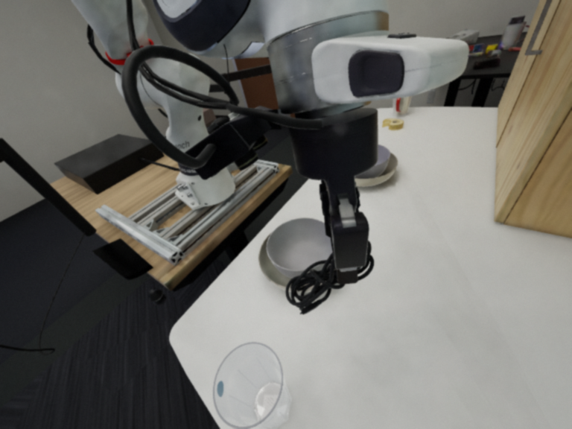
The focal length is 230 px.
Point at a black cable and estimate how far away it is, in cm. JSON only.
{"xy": [331, 279], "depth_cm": 25.9}
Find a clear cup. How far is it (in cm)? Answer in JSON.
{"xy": [238, 401], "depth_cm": 35.0}
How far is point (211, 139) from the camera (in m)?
0.141
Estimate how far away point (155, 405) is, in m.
1.054
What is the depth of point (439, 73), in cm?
11.8
